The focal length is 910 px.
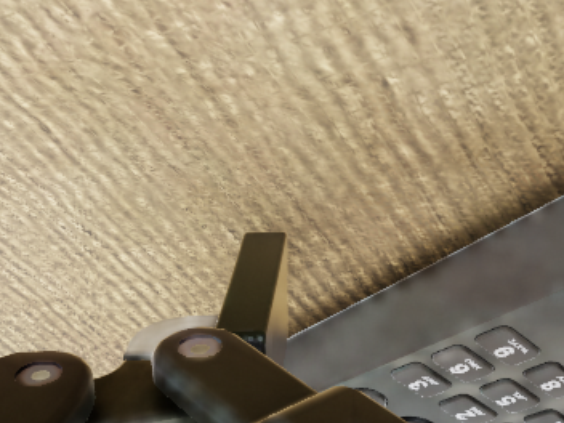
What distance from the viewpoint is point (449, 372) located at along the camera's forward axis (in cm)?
15.9

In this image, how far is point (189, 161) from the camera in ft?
0.498

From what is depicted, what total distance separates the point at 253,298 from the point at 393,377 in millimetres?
42

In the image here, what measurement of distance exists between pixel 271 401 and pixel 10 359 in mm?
34

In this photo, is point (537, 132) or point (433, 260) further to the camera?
point (433, 260)

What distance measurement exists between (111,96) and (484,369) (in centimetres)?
7.7

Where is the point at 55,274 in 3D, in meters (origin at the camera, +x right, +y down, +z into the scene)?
(-0.046, 0.013, 0.188)

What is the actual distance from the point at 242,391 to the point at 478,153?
0.061 m

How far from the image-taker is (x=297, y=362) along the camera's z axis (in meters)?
0.179

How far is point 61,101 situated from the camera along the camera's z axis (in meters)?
0.145

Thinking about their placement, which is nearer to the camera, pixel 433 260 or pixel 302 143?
pixel 302 143

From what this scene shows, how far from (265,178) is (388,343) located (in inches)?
1.48

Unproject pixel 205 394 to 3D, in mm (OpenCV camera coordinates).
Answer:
(-9, 21, 104)

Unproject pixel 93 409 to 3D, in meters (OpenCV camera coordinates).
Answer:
(-0.023, 0.024, 0.112)

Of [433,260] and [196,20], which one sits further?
[433,260]

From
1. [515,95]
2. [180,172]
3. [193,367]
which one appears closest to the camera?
[193,367]

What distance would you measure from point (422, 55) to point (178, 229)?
61 millimetres

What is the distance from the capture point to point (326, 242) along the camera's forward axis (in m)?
0.165

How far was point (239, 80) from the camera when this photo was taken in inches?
5.31

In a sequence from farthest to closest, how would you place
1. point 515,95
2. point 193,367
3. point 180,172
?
point 180,172 → point 515,95 → point 193,367

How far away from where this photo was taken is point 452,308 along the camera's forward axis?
0.153 m

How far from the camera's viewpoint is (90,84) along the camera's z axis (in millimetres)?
141

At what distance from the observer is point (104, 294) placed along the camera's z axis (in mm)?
190
